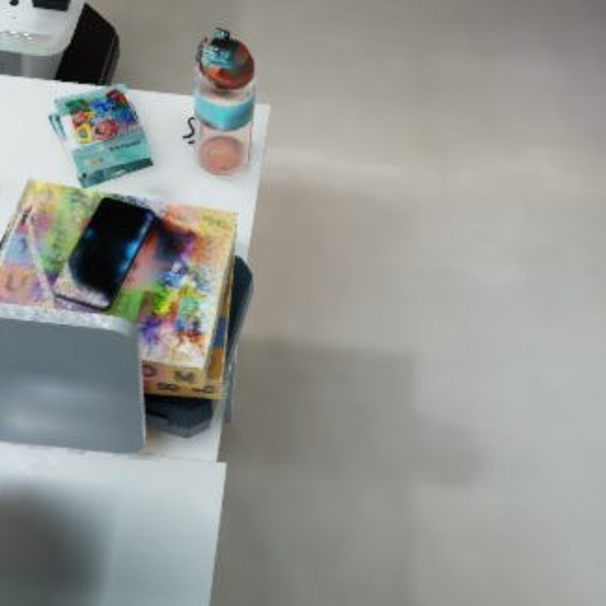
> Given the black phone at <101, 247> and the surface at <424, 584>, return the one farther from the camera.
In this photo, of the black phone at <101, 247> and the surface at <424, 584>, the more distant one is the surface at <424, 584>.
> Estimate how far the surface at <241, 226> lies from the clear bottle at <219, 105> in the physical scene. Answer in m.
From the clear bottle at <219, 105> to the surface at <241, 226> it is 0.21 m.
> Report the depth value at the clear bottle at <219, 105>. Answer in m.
The clear bottle at <219, 105> has a depth from the camera of 1.59 m.
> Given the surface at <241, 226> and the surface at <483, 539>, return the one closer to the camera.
Between the surface at <241, 226> and the surface at <483, 539>, the one closer to the camera is the surface at <241, 226>.
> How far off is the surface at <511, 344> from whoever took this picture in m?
The surface at <511, 344> appears at a camera distance of 2.51 m.
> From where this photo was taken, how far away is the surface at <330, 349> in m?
In camera coordinates, the surface at <330, 349> has a depth of 2.45 m.
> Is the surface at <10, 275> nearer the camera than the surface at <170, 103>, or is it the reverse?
Comparing the surface at <10, 275> with the surface at <170, 103>, the nearer to the camera is the surface at <10, 275>.
